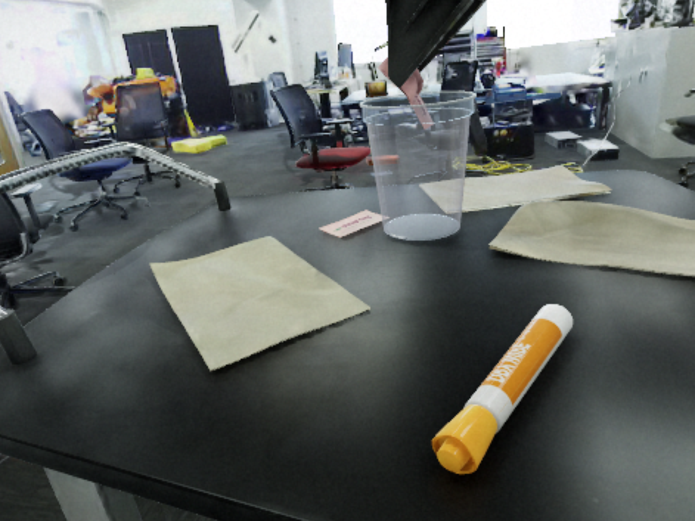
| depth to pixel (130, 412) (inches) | 9.4 |
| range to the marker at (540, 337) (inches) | 9.3 |
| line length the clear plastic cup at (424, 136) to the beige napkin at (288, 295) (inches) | 6.1 |
